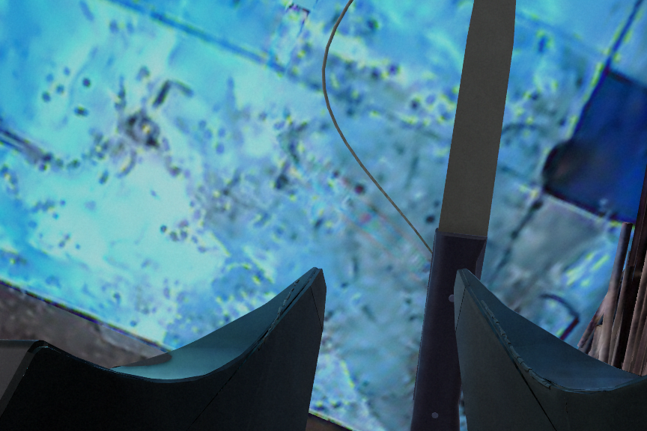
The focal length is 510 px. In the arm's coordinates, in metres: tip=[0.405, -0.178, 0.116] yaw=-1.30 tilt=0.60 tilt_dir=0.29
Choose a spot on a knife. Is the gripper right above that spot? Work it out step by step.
Knife: at (485, 39)
Where the gripper would land: (396, 211)
Offset right in the picture ≈ 0.030 m
Offset up in the picture ≈ 0.063 m
Picture right, in the arm's axes = (cos(yaw), sin(yaw)) = (cos(-1.30), sin(-1.30)) = (0.267, -0.964)
Picture up, in the arm's axes = (-sin(yaw), cos(yaw)) = (0.964, 0.267)
Move = offset right * picture right + offset up * picture up = 0.030 * (0.267, -0.964) + 0.063 * (0.964, 0.267) = (0.069, -0.012) m
Goal = tip + move = (0.405, -0.178) + (0.069, -0.012) = (0.474, -0.190) m
Distance to move = sqrt(0.069^2 + (-0.012)^2) = 0.070 m
Lined up (within 0.02 m)? 0.070 >= 0.02, so no
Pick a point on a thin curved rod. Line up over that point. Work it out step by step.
Thin curved rod: at (323, 64)
Where the gripper would land: (396, 211)
Offset right in the picture ≈ -0.027 m
Offset up in the picture ≈ 0.055 m
Picture right, in the arm's axes = (cos(yaw), sin(yaw)) = (cos(-1.30), sin(-1.30)) = (0.267, -0.964)
Picture up, in the arm's axes = (-sin(yaw), cos(yaw)) = (0.964, 0.267)
Move = offset right * picture right + offset up * picture up = -0.027 * (0.267, -0.964) + 0.055 * (0.964, 0.267) = (0.046, 0.041) m
Goal = tip + move = (0.405, -0.178) + (0.046, 0.041) = (0.451, -0.137) m
Distance to move = sqrt(0.046^2 + 0.041^2) = 0.062 m
Lined up before the move (within 0.02 m)? 0.062 >= 0.02, so no
